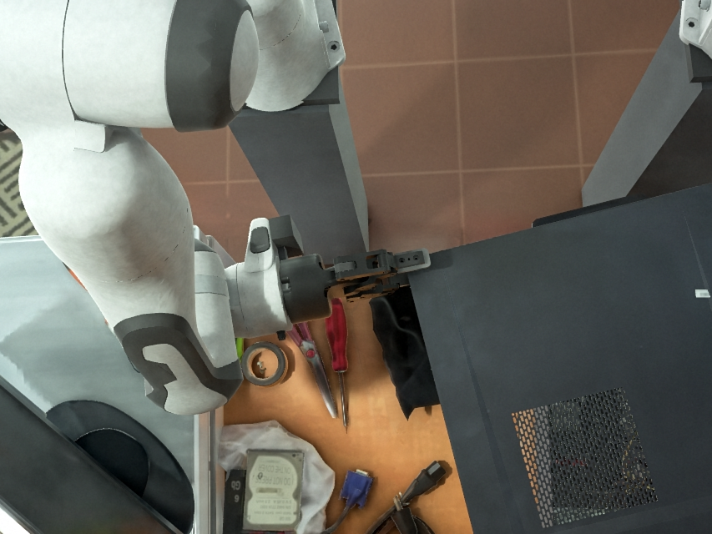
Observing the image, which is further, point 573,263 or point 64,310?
point 64,310

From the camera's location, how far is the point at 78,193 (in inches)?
23.42

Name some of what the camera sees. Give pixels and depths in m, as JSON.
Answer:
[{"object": "white plastic bag", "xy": [237, 450], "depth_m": 1.158}, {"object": "dark computer casing", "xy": [512, 319], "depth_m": 1.013}, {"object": "silver hard drive", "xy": [275, 491], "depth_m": 1.139}, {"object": "red handled screwdriver", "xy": [335, 341], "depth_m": 1.183}, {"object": "black power cord", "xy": [419, 486], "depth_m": 1.138}, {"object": "red scissors", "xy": [315, 366], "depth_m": 1.193}]

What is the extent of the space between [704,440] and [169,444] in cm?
61.7

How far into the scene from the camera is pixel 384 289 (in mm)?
1062

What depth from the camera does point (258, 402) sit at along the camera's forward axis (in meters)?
1.197

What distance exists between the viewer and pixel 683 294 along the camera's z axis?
100.2 centimetres

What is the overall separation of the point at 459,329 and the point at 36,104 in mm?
569

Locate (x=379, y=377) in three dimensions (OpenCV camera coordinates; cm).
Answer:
(3.1, 14.7, 119.2)

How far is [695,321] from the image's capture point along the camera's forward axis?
99.5cm

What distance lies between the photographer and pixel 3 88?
57.7 centimetres

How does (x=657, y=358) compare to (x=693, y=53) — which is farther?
(x=693, y=53)

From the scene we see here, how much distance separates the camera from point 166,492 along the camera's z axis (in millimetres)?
1067

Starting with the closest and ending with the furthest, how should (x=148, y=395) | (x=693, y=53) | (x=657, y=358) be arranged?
1. (x=148, y=395)
2. (x=657, y=358)
3. (x=693, y=53)

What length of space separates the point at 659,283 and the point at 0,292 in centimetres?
81.3

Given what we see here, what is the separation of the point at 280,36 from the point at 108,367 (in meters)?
0.458

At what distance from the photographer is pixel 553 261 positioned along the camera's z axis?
102.2cm

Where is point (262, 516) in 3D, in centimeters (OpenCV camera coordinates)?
(-11.8, 31.4, 112.7)
